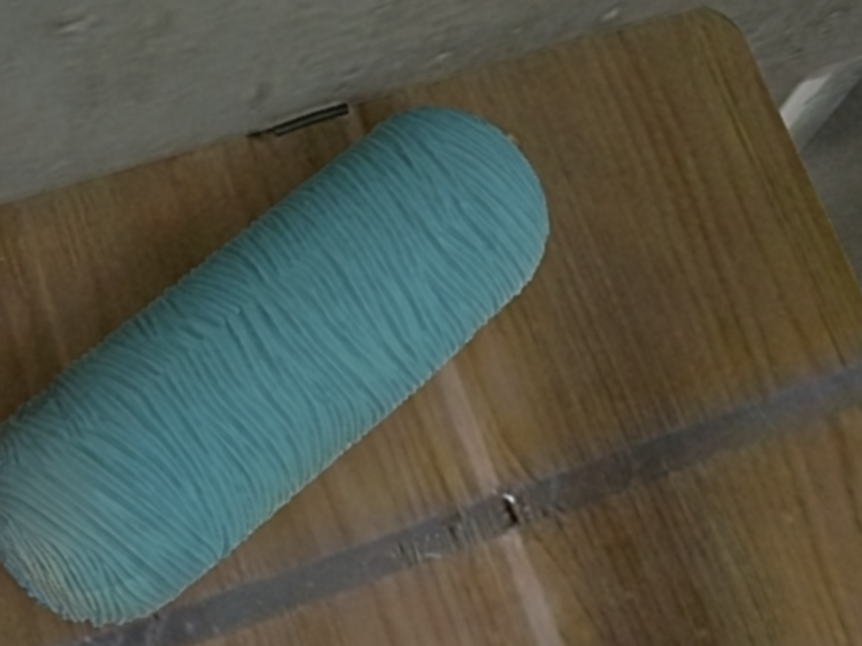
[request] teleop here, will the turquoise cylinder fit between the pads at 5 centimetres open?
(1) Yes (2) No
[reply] 2
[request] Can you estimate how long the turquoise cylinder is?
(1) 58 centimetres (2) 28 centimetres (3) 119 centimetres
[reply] 2
